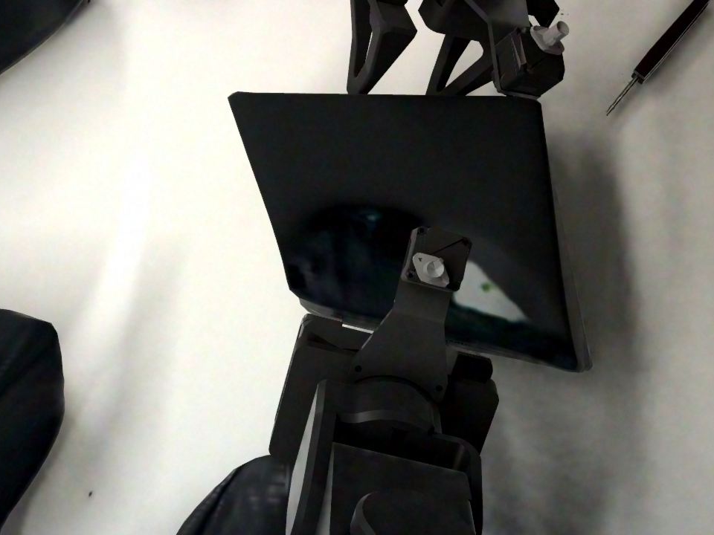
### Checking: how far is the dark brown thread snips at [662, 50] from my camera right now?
It's 25.6 in away.

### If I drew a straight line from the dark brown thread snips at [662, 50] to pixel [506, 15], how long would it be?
Straight line: 7.4 in.

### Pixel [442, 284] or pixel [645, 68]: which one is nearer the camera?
Pixel [442, 284] is nearer.

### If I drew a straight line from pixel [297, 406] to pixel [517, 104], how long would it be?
They're about 8.7 in apart.

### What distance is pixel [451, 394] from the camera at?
Pixel [451, 394] sits about 19.1 in away.

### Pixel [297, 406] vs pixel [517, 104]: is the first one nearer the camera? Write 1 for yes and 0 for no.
1

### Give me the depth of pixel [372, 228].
About 21.5 in from the camera.

